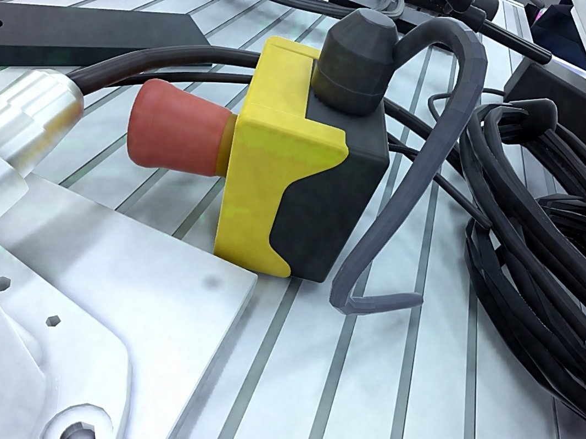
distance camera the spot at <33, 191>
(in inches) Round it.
7
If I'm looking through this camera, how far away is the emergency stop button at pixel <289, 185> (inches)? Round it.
6
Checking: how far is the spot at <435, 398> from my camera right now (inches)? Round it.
7
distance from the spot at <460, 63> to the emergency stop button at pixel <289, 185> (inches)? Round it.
3
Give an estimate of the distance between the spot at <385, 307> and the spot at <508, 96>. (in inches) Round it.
12
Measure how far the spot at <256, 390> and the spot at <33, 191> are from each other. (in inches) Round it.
5
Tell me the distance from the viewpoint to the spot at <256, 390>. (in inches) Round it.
6
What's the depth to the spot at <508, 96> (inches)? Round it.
15
